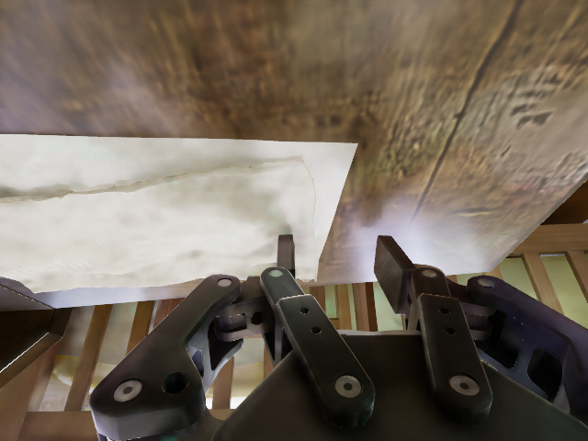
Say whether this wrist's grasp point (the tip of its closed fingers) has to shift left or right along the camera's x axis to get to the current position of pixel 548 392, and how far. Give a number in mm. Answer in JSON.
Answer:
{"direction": "right", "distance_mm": 56}

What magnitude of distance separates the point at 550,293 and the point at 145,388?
90.5cm

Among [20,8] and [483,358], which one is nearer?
[20,8]

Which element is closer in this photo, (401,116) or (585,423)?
(585,423)

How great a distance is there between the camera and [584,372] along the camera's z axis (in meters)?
0.082

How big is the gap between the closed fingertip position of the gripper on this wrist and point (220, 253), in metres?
0.060

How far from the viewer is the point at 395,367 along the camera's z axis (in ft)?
0.279

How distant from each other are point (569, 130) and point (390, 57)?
82 mm

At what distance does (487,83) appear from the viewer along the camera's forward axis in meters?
0.107

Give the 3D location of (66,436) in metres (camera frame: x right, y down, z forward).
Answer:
(-0.444, 0.423, 0.658)

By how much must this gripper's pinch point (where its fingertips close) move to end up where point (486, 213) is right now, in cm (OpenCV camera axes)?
(8.0, -2.0, 0.3)

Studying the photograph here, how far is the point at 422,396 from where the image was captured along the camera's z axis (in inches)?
3.03

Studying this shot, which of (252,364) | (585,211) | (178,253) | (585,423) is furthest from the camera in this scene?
(585,211)

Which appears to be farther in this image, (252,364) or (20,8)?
(252,364)

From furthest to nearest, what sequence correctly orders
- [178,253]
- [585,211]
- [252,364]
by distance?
[585,211] > [252,364] > [178,253]

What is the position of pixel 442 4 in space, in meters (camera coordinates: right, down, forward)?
(0.038, -0.055, 0.086)

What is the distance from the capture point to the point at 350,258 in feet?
0.700

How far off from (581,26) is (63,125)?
15.8 centimetres

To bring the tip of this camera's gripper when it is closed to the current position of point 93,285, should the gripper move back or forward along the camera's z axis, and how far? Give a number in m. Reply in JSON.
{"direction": "forward", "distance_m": 0.024}

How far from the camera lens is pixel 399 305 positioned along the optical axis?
0.140 meters

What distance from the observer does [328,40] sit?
0.092 m

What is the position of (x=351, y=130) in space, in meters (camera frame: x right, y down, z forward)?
(0.021, -0.032, 0.121)

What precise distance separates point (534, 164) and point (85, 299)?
28.7 centimetres

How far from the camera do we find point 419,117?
0.117 meters

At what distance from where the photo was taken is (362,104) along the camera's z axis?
111mm

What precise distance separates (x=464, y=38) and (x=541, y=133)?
0.197 feet

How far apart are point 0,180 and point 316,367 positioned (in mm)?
133
